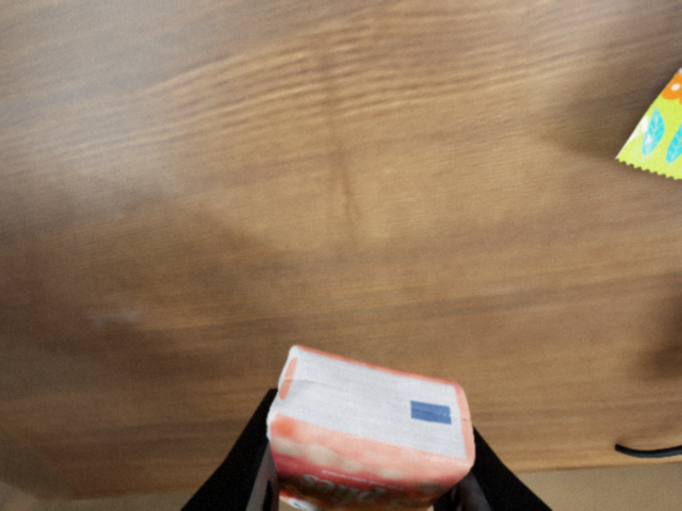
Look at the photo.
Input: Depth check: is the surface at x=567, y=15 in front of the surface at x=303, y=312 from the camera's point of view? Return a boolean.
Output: true
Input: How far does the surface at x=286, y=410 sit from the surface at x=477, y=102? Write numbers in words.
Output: thirteen centimetres
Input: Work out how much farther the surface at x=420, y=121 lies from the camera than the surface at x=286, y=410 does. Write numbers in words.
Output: six centimetres
